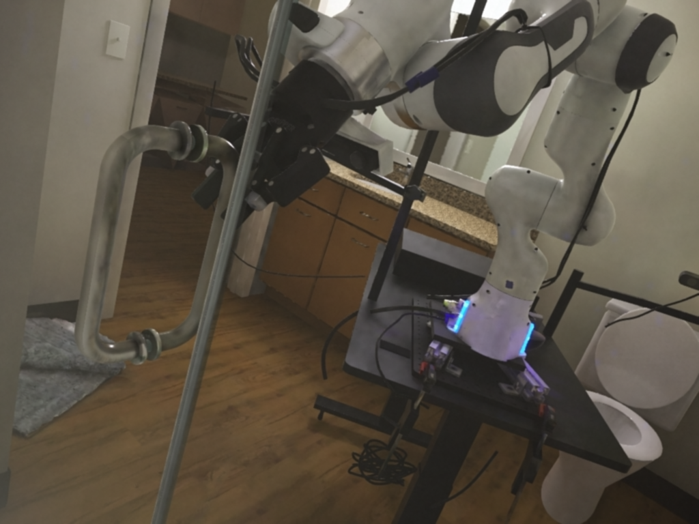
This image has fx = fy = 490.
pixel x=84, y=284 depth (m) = 0.40
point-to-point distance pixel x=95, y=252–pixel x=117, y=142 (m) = 0.09
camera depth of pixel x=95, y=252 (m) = 0.39
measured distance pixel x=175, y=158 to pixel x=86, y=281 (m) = 0.12
